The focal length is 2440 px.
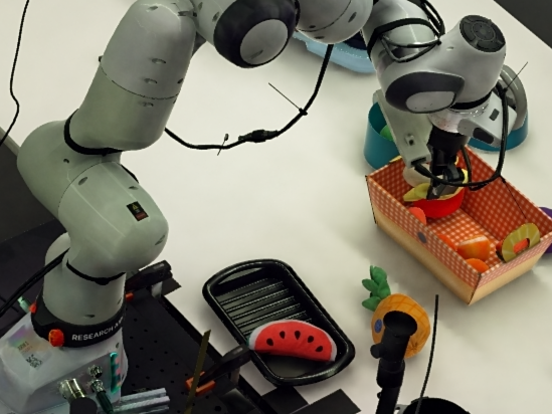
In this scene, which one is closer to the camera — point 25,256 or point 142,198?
point 142,198

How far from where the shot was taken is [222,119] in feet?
13.103

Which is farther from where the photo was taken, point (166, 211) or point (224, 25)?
point (166, 211)

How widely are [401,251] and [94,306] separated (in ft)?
2.224

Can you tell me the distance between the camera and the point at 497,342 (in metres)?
3.704

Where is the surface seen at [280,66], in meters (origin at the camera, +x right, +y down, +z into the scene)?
(0.007, -0.235, 4.101)

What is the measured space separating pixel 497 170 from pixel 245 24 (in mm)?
565

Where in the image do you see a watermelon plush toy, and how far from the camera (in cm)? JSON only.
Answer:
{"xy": [297, 342], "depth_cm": 360.0}

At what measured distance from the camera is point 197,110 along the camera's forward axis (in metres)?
4.003

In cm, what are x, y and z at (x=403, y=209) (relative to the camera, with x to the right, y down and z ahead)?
(19.6, 0.4, 374.3)

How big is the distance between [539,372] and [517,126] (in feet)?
1.619

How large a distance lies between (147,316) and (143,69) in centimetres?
62.8

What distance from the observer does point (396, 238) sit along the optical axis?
3824 millimetres

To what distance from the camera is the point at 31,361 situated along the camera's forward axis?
335.5 cm

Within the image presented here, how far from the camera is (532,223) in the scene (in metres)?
3.710

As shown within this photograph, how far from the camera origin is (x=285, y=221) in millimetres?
3840

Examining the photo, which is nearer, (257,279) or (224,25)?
(224,25)

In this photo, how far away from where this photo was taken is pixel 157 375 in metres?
3.517
